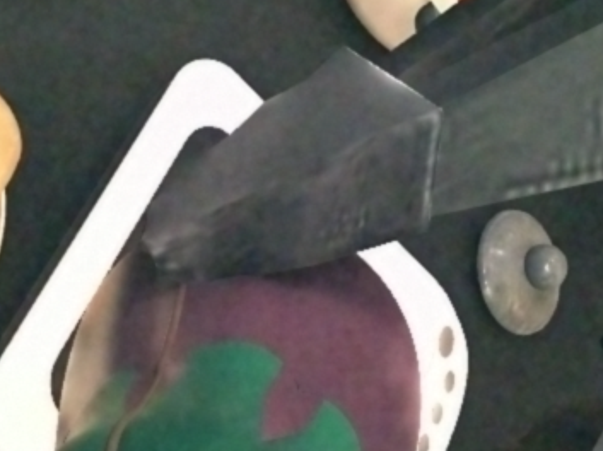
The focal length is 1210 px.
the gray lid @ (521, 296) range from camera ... 534 millimeters
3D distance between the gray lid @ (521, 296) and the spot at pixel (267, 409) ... 442 millimeters
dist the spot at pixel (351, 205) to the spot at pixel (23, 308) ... 257 millimeters
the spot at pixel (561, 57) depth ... 118 millimeters
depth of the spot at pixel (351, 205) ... 122 millimeters
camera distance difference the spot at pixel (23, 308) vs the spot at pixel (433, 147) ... 242 millimeters
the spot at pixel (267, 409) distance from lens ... 103 millimeters
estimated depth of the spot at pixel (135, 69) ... 428 millimeters
